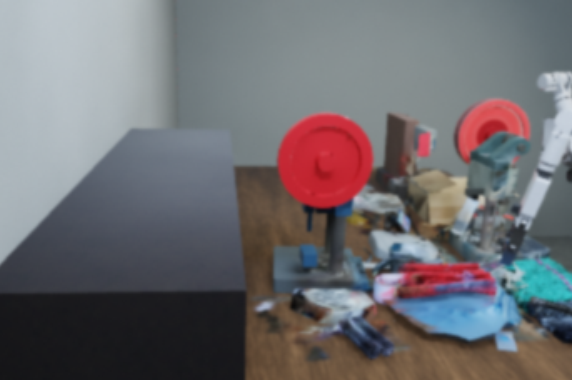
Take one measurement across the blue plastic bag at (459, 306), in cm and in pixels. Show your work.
True size: about 34.0 cm
Endpoints: (406, 298), (521, 317)
Size in pixels = sqrt((521 - 406)^2 + (317 - 298)^2) = 117 px
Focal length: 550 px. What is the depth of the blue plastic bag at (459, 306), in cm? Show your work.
Distance = focal length * true size / size in pixels = 550 * 34.0 / 117 = 159.8 cm
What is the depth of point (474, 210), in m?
1.995
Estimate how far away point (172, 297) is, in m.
0.742
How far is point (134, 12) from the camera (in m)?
2.126
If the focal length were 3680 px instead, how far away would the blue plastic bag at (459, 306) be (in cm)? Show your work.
Distance = focal length * true size / size in pixels = 3680 * 34.0 / 117 = 1069.4 cm
